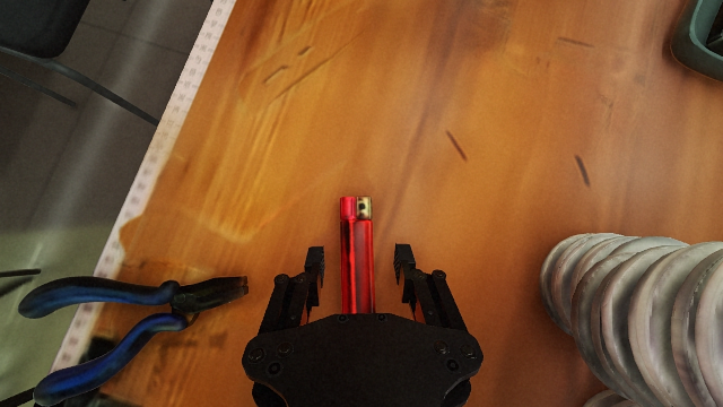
- Which way should you move, and how far in each direction, so you point directly at the teal glasses case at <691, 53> (cm)? Tell me briefly.
- Move 22.9cm right and 10.4cm up.
- How far is it, along the gripper's heading, from the fingertips to the teal glasses case (cm)? Tell me briefly.
- Roughly 7.9cm ahead of the tips.
- Forward gap along the gripper's pointing direction between gripper tips and the point at <717, 11> (cm)? Tell me briefly.
- Roughly 11.5cm ahead of the tips.
